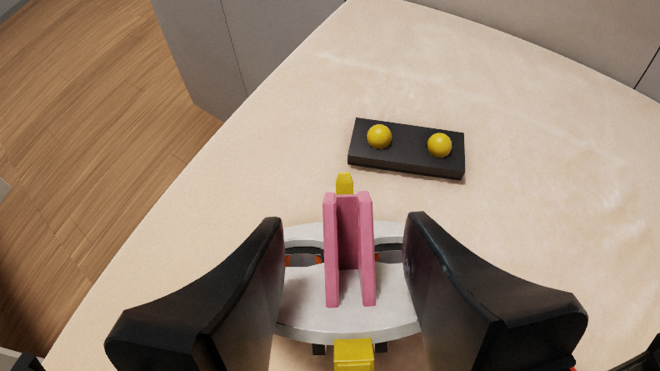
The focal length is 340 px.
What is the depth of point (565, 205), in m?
0.215
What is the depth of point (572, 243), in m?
0.197
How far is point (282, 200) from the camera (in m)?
0.229
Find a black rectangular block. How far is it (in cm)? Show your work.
Pixel: (408, 147)
Endpoints: (351, 140), (464, 157)
Size in the image = √((464 - 351)² + (157 - 140)²) = 114 px
Real size ≈ 8.4 cm
Distance = focal length · real size / size in the image = 340 · 8.4 / 114 = 25.1 cm
